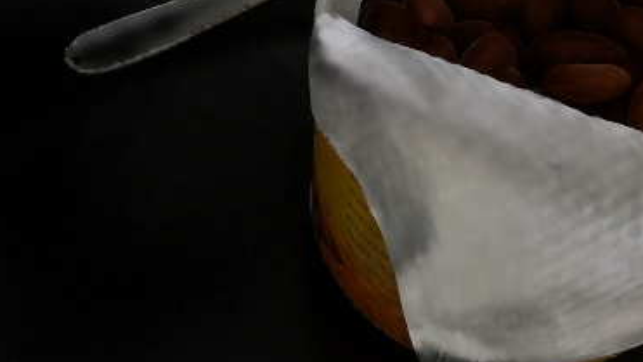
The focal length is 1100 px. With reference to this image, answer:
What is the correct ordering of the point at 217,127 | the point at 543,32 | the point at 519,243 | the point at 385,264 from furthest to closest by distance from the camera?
the point at 217,127, the point at 543,32, the point at 385,264, the point at 519,243

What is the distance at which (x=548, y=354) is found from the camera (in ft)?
0.569

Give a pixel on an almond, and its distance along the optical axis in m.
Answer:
(576, 52), 0.225 m

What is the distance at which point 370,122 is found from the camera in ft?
0.571

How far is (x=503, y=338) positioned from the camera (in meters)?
0.174

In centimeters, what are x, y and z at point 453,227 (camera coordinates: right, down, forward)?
(2.0, 0.7, 17.2)

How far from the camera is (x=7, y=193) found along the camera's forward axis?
0.821ft

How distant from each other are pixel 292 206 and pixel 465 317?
0.082 m

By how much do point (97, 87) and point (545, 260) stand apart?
0.136 m

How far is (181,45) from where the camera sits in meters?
0.275

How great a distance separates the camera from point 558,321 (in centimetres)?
17.2

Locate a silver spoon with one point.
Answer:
[120, 47]

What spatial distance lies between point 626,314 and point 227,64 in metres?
0.132

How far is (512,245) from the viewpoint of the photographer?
0.171 m

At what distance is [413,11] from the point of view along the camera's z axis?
0.221m

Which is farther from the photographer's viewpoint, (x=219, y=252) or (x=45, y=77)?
(x=45, y=77)

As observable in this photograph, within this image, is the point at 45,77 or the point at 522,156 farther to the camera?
the point at 45,77

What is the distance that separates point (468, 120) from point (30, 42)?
14.2 cm

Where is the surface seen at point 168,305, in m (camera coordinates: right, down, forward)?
(-0.033, 0.027, 0.236)
